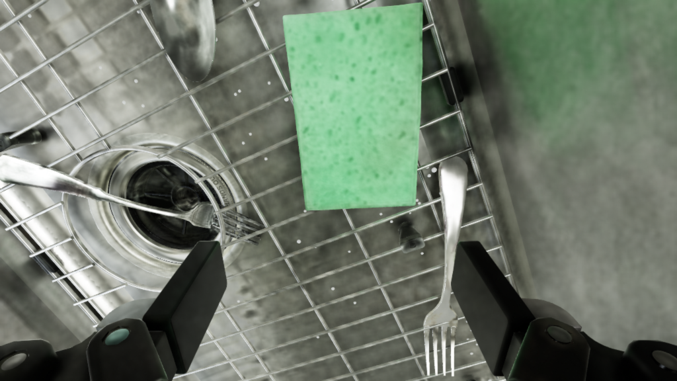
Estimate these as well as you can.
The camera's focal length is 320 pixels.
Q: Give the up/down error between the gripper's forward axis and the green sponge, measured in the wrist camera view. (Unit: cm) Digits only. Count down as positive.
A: -3.7
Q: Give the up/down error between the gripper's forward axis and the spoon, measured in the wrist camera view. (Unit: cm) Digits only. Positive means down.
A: -8.4
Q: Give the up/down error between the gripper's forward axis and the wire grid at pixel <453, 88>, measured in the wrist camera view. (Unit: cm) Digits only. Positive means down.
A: -4.8
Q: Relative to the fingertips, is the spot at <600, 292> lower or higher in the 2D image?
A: lower
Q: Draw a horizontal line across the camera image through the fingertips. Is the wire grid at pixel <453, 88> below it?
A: no
